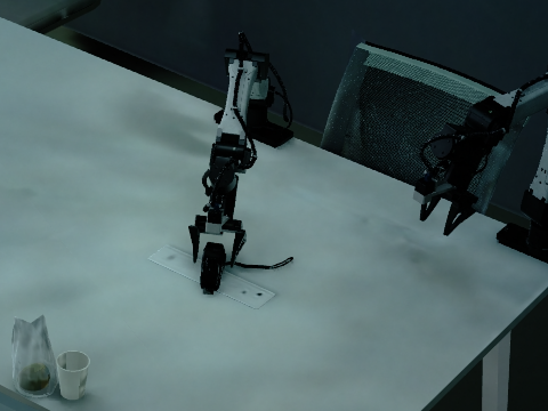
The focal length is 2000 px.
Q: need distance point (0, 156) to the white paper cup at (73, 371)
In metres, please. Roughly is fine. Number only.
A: 0.9
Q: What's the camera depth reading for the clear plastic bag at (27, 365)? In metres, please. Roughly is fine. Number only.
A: 4.0
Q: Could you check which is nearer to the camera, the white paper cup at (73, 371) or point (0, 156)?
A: white paper cup at (73, 371)
